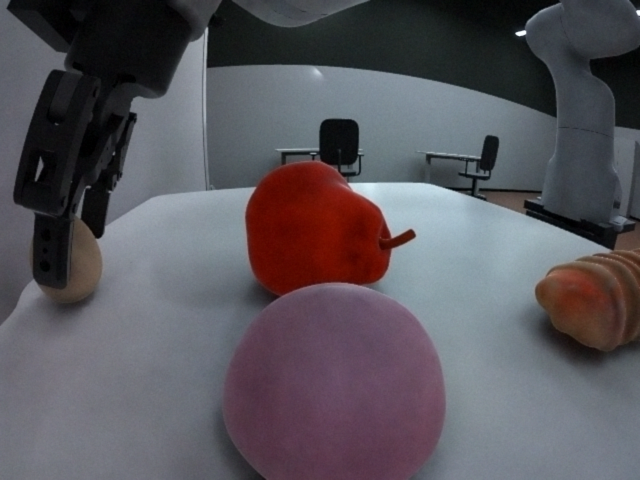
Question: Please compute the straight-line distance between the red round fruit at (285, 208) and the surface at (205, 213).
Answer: around 26 cm

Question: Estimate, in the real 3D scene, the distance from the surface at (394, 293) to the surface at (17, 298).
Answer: around 29 cm

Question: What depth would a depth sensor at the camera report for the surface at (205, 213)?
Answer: around 36 cm

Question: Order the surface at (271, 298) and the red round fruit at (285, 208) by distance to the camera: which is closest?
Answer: the red round fruit at (285, 208)

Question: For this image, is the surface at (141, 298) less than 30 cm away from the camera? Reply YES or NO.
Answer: YES

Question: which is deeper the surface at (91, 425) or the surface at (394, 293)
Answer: the surface at (394, 293)

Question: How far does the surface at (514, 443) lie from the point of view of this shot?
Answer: around 6 cm

